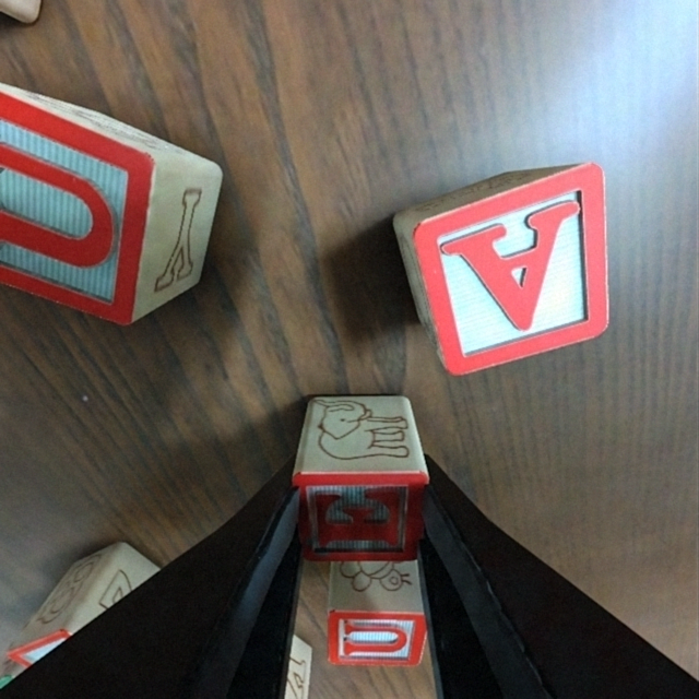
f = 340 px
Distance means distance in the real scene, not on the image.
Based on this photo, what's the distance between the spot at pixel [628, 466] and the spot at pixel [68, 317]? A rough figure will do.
18 cm
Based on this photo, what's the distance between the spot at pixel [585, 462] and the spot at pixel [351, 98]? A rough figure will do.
13 cm
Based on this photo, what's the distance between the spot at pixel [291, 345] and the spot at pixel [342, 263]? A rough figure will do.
3 cm
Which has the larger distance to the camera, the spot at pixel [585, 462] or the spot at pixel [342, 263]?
The spot at pixel [585, 462]
